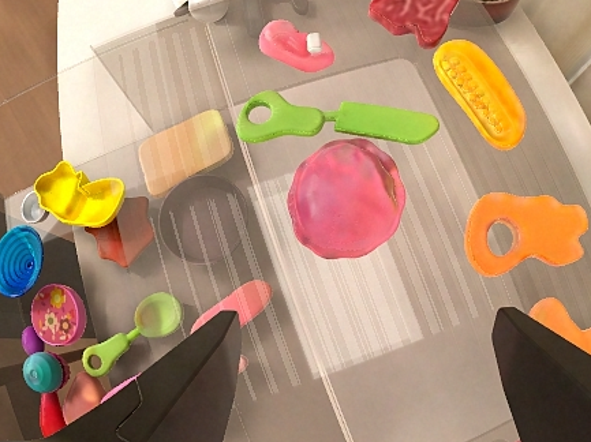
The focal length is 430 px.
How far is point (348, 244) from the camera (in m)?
0.184
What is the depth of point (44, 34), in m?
1.088
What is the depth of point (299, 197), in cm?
18.7
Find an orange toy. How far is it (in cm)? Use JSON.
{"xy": [554, 246], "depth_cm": 18.9}
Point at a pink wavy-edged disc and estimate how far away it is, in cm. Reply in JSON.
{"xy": [366, 198], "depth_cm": 18.1}
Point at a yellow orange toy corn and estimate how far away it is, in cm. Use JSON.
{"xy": [479, 94], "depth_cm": 20.8}
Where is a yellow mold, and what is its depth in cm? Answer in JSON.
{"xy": [56, 184], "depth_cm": 30.0}
